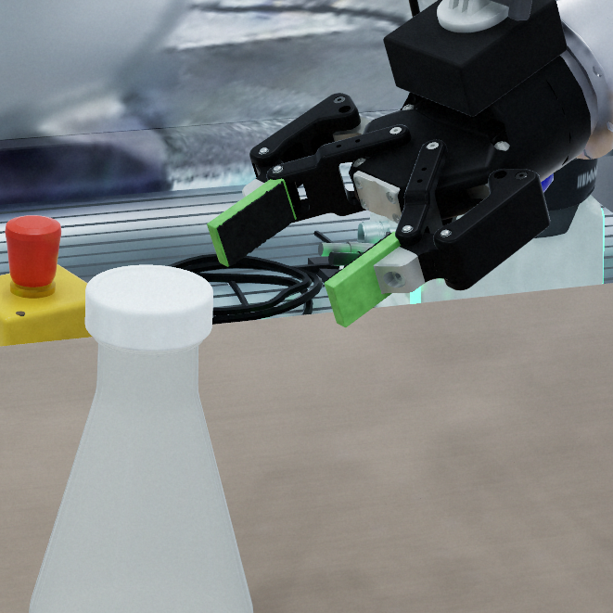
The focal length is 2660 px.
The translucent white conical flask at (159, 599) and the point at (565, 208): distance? about 0.70 m
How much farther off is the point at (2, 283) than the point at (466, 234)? about 0.60 m
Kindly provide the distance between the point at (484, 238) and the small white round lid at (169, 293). about 0.14 m
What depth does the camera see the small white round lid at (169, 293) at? about 1.13 m
